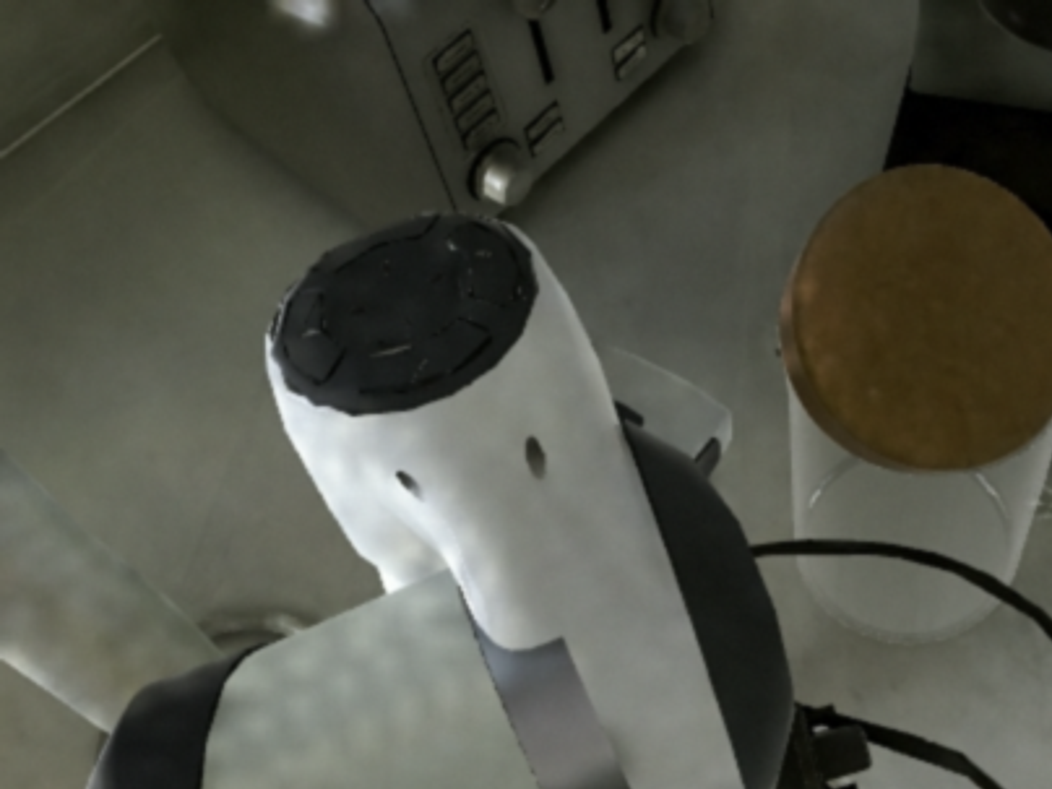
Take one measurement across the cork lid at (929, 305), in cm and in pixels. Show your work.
Real span ≈ 11.6 cm
Endpoints: (929, 164), (929, 471)
Span in the image = 471 - 164 = 307 px
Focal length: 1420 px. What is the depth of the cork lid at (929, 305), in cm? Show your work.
Depth = focal length × real span / span in the image = 1420 × 11.6 / 307 = 53.7 cm
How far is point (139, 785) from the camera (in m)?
0.33
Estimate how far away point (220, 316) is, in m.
0.83
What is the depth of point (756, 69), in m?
0.87
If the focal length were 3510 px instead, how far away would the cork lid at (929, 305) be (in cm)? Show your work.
Depth = focal length × real span / span in the image = 3510 × 11.6 / 307 = 132.6 cm
